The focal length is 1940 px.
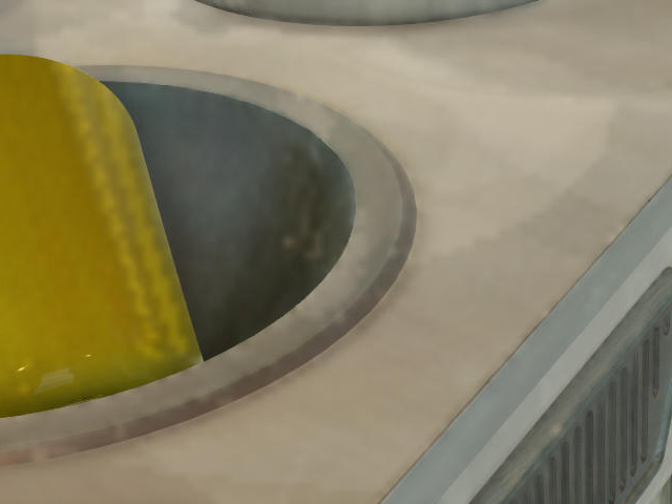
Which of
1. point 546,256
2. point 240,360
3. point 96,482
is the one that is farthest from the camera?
point 546,256

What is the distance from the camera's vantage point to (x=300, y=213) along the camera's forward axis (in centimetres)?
42.9

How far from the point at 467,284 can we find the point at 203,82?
0.112 m

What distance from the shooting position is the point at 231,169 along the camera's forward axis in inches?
17.53

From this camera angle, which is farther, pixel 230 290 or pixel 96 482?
pixel 230 290

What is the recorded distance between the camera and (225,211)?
17.63 inches

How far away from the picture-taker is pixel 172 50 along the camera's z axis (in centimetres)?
46.9

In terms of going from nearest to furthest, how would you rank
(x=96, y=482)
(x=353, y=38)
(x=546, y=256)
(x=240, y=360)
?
(x=96, y=482)
(x=240, y=360)
(x=546, y=256)
(x=353, y=38)

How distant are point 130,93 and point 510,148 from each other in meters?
0.095

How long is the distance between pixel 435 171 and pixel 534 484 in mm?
73

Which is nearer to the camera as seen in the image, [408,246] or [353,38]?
[408,246]

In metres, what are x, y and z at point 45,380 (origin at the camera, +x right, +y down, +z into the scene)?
(-0.053, 0.024, 0.355)

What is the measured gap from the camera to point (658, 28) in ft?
1.517

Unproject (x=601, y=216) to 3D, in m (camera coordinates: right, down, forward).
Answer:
(0.052, -0.007, 0.381)

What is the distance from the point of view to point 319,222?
1.385 ft

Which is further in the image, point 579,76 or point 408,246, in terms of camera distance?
point 579,76

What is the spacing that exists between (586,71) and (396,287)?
105 mm

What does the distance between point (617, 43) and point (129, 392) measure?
177 millimetres

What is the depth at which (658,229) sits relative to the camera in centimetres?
39.4

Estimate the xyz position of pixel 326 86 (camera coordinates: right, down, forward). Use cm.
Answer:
(-0.2, -3.8, 44.5)

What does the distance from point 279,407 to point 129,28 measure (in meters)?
0.181

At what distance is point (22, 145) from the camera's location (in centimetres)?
38.8

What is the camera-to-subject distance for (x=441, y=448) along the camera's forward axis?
31.9 centimetres
